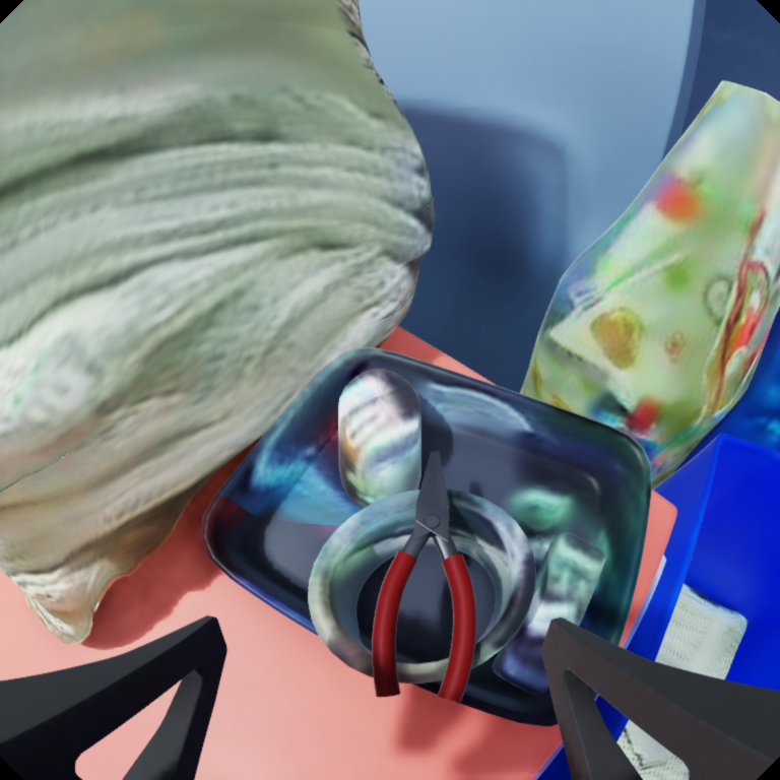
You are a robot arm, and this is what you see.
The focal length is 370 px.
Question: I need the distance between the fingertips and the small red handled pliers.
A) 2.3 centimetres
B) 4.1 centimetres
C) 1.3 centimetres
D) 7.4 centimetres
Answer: D

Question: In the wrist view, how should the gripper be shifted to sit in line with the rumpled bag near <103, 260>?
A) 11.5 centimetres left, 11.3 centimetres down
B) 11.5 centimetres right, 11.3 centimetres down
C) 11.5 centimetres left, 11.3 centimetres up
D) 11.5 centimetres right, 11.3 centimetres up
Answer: C

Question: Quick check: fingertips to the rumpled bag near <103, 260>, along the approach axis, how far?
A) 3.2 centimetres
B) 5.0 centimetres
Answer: B

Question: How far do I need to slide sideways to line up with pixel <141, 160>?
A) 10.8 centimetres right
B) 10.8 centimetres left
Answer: B

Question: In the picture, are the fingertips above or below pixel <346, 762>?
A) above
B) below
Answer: A

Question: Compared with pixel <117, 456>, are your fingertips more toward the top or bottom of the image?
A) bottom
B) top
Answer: A

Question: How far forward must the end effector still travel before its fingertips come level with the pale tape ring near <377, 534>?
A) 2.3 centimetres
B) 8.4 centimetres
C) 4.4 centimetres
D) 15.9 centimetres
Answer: B

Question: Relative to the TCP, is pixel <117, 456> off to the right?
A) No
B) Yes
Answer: A

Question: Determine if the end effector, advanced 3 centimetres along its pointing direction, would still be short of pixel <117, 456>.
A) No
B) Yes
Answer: B

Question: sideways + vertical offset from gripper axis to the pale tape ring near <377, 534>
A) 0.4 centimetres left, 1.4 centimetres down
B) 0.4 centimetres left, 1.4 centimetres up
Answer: A

